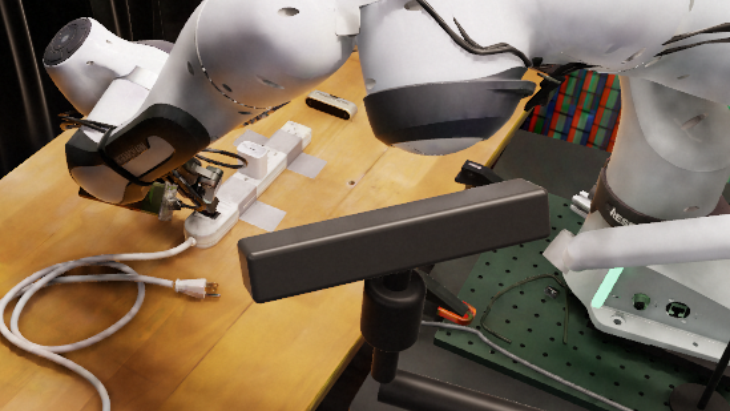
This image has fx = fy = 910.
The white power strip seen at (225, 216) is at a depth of 124.0cm.
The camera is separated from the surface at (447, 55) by 63.6cm.
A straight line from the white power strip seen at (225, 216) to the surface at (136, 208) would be 20.9cm long.
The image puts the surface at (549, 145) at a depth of 133.4cm.
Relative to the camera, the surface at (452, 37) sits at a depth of 63.4cm.
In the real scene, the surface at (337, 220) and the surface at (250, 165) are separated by 79.4cm, point to point.
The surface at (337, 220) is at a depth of 51.0cm.
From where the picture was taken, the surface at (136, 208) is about 104.6cm away.
